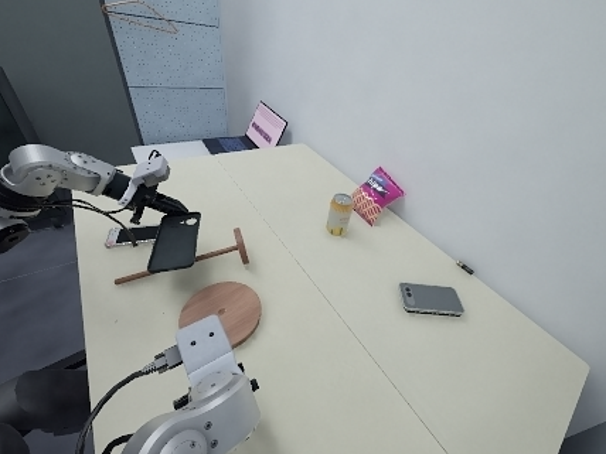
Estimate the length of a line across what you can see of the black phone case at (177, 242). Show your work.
Physical size: about 8.0 cm
Edge pixels: (155, 239), (196, 245)
Size in pixels = sqrt((196 - 155)^2 + (245 - 239)^2) = 41 px
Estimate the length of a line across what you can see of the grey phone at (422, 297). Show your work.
Physical size: about 15.0 cm
Edge pixels: (400, 295), (461, 301)
Size in pixels = sqrt((461 - 400)^2 + (301 - 295)^2) = 61 px
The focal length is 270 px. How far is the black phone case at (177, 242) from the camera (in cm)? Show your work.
Distance = focal length * physical size / size in pixels = 270 * 8.0 / 41 = 52.7 cm
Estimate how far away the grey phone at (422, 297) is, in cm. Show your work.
Distance = focal length * physical size / size in pixels = 270 * 15.0 / 61 = 66.4 cm
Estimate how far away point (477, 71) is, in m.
0.608
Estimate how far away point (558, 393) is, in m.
0.525
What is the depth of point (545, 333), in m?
0.636
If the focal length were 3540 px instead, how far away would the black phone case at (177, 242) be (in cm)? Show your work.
Distance = focal length * physical size / size in pixels = 3540 * 8.0 / 41 = 690.7 cm
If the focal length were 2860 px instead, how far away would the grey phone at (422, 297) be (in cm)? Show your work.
Distance = focal length * physical size / size in pixels = 2860 * 15.0 / 61 = 703.3 cm
